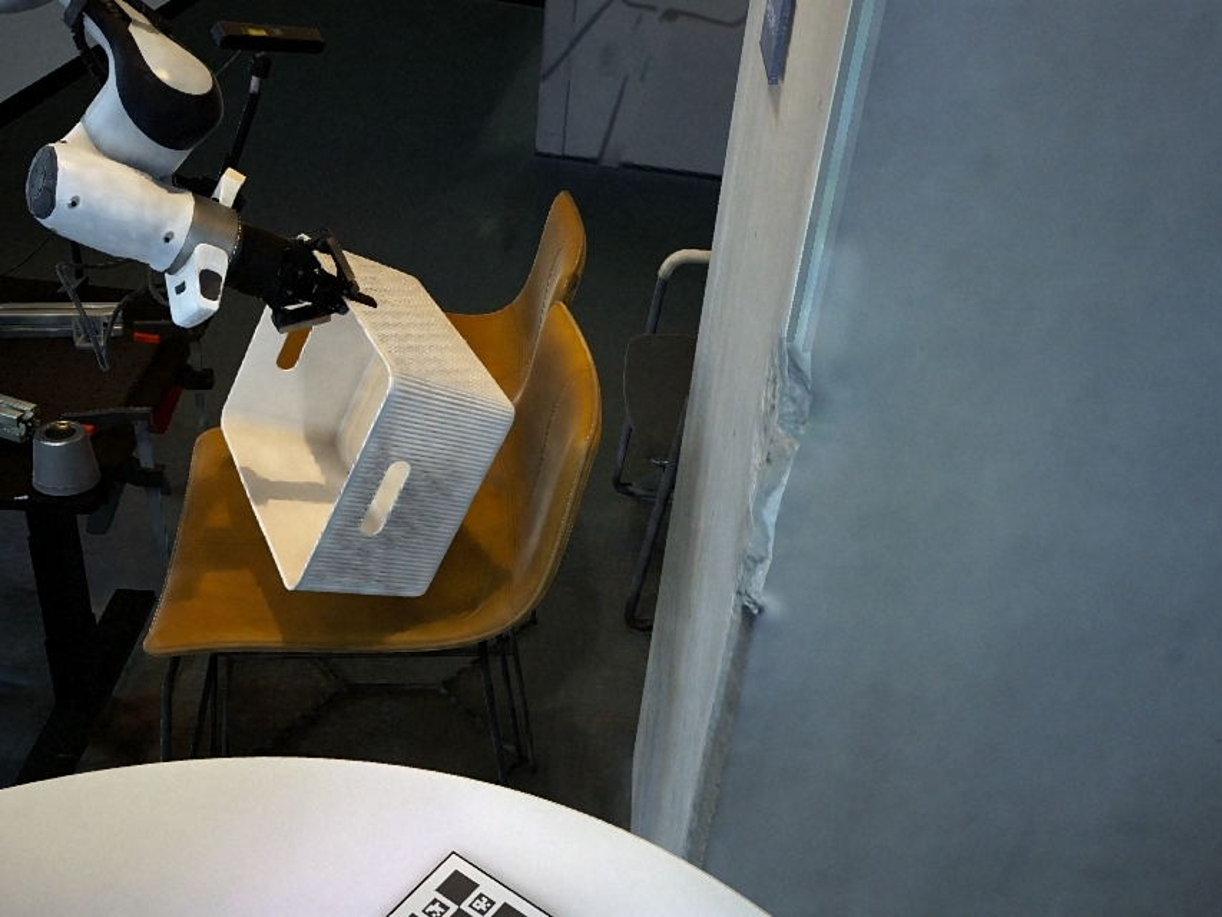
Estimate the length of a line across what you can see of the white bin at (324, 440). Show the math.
True size ≈ 39.6 cm
Edges: (280, 575), (426, 292)
Apparent size = sqrt((426 - 280)^2 + (575 - 292)^2) = 318 px
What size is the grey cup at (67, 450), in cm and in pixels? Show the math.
True size ≈ 9.6 cm
Edges: (67, 420), (67, 495)
Apparent size = 495 - 420 = 75 px
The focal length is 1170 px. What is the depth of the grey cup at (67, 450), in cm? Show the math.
Distance = focal length * true size / apparent size = 1170 * 9.6 / 75 = 149.8 cm
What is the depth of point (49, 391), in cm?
164.5
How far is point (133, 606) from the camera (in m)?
2.225
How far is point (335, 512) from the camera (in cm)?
125.4
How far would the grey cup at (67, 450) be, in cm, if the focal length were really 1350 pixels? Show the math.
Distance = focal length * true size / apparent size = 1350 * 9.6 / 75 = 172.8 cm
